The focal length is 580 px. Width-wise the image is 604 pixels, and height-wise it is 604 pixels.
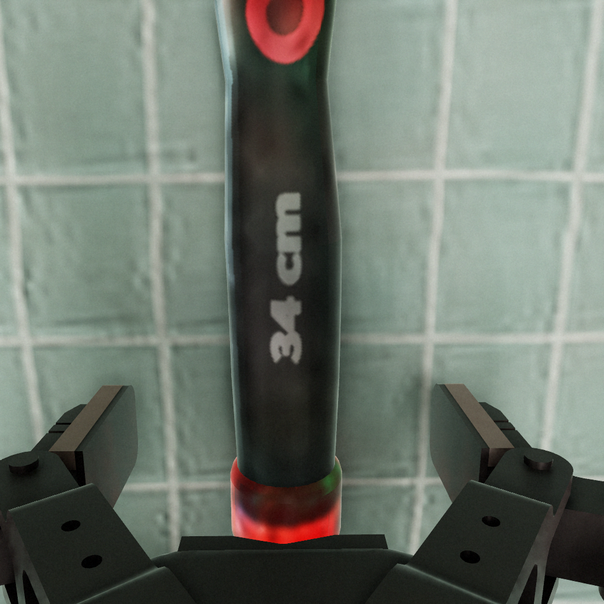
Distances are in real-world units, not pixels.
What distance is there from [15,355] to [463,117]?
0.469 ft

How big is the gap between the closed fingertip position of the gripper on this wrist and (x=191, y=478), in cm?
4.6

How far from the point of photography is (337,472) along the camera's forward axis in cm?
15.4

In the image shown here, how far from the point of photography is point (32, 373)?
0.553ft

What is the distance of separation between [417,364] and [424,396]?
1.1 cm

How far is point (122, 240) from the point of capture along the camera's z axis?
0.523ft

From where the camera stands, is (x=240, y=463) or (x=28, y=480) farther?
(x=240, y=463)

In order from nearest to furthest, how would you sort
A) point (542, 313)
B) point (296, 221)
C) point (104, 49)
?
point (296, 221) < point (104, 49) < point (542, 313)

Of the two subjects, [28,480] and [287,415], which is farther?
[287,415]

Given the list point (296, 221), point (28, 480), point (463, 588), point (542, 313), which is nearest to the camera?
point (463, 588)

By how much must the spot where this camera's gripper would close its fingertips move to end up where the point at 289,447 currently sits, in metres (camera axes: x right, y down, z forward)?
(0.002, 0.006, -0.012)

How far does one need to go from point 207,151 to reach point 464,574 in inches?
4.77

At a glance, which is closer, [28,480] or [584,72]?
[28,480]

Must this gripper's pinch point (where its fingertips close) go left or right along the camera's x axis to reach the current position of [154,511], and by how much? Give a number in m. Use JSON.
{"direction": "left", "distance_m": 0.042}

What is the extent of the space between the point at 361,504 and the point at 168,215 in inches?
4.21

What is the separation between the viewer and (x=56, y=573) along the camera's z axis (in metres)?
0.070

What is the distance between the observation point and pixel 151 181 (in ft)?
0.512

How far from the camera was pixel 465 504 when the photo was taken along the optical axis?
8.4 cm

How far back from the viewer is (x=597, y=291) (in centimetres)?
16.8

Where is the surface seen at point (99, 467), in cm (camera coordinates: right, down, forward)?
(-4.2, 3.5, 12.1)

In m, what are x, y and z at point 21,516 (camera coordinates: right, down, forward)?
(-0.039, 0.030, 0.081)

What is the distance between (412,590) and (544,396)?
0.418ft

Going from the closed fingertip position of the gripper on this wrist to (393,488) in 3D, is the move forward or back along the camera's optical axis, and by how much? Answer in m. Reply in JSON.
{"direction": "forward", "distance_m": 0.028}

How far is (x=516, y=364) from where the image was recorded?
173 mm

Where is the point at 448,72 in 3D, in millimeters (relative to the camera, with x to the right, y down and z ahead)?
(39, -61, 152)

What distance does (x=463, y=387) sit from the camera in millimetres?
143
